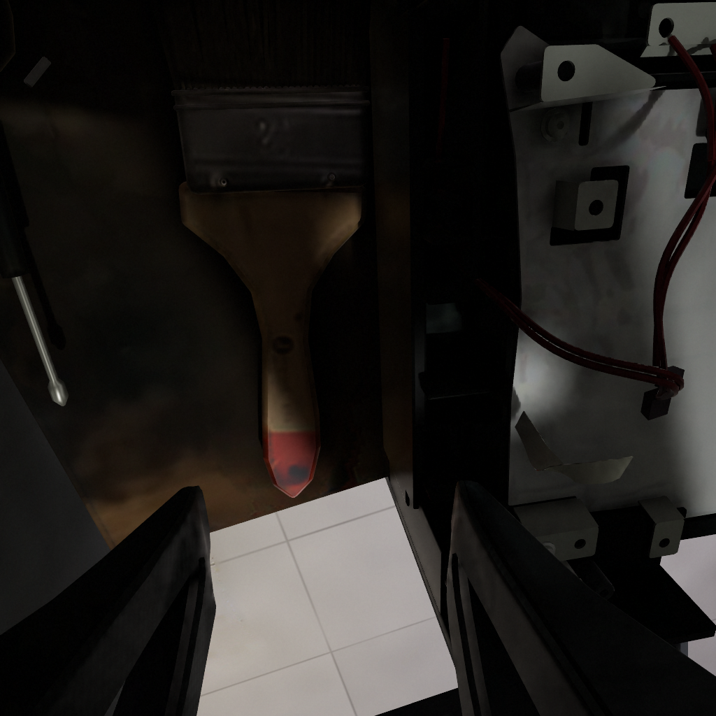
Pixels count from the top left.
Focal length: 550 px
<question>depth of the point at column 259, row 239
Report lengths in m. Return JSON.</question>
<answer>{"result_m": 0.191}</answer>
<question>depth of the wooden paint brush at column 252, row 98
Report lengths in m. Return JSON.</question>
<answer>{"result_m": 0.171}</answer>
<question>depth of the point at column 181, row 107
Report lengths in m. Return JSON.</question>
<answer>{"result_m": 0.168}</answer>
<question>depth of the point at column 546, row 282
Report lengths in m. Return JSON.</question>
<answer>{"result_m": 0.142}</answer>
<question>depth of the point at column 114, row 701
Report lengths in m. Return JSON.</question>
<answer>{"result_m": 0.273}</answer>
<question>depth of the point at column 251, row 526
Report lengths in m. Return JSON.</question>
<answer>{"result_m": 1.002}</answer>
